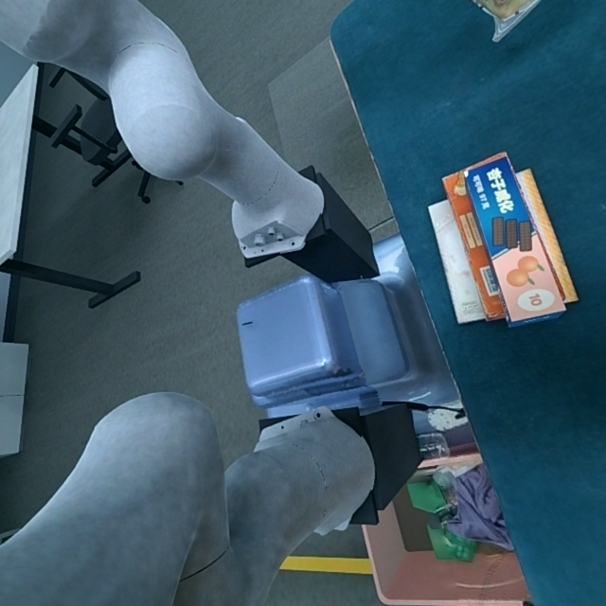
**Question:** Estimate the camera's range to pixel 315,343. Report lengths in inches.
**Answer:** 22.3 in.

**Question:** Tell me if pixel 442,147 is nearer to the camera than 50 in. Return a boolean.
**Answer:** True

**Question:** Pixel 297,280 is how far from the camera (inches)?
**Answer:** 24.3 in.

**Question:** From the camera's point of view, is pixel 103,587 or pixel 267,148 farther away?
**Answer:** Pixel 267,148.

**Question:** How far into the scene is pixel 472,5, counting from the camera (inches)?
**Answer:** 22.8 in.

**Question:** camera to pixel 391,33 distance pls
Report lengths in inches.
**Answer:** 25.9 in.

**Question:** Please determine how far apart pixel 472,5 and pixel 297,280 are. Report lengths in inches.
**Answer:** 23.6 in.

